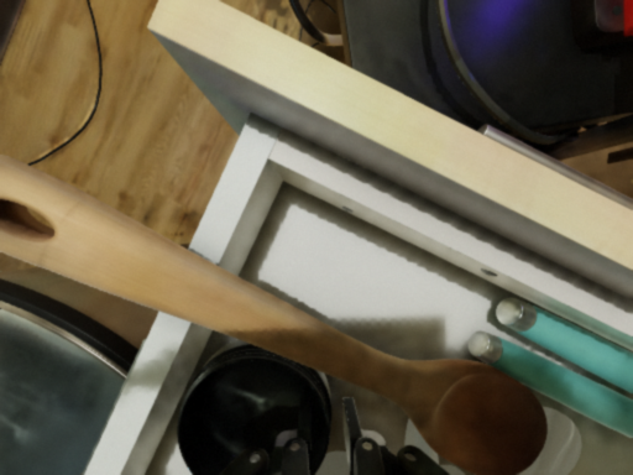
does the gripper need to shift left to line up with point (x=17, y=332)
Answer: yes
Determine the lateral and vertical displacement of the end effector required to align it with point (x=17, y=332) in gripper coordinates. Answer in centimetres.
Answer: 32.1 centimetres left, 2.2 centimetres up
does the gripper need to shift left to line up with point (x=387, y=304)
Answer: no
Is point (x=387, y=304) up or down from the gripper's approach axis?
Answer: up
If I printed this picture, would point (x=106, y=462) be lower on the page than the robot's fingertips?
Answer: yes
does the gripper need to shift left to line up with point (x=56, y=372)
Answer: yes
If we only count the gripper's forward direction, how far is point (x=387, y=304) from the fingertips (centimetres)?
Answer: roughly 0.5 centimetres
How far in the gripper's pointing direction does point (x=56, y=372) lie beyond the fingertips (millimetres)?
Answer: roughly 95 millimetres
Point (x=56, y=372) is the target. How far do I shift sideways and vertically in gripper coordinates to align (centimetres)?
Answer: 28.3 centimetres left, 2.2 centimetres down
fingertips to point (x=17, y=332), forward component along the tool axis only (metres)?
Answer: roughly 0.091 metres
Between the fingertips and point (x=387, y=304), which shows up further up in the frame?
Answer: point (x=387, y=304)
